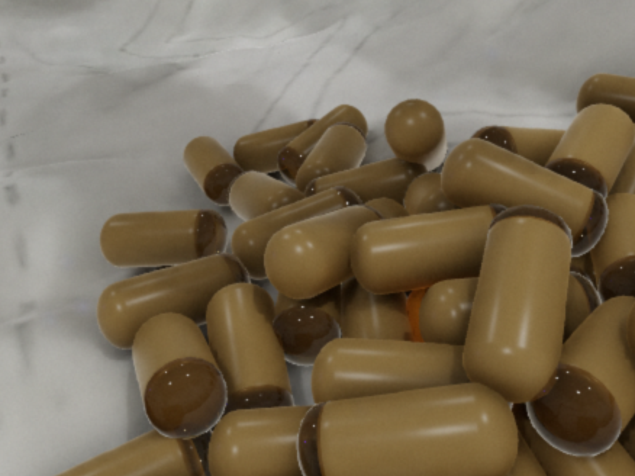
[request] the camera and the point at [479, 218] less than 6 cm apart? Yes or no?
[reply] No.
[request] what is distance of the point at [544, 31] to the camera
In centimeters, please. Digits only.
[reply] 18.4
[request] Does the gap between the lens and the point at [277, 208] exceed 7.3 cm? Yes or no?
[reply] Yes.
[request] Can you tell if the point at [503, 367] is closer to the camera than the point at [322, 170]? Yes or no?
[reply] Yes.
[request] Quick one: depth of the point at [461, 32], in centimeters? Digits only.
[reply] 22.6
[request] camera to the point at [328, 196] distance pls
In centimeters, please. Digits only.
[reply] 13.5
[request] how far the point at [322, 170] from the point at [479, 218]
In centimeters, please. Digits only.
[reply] 5.4
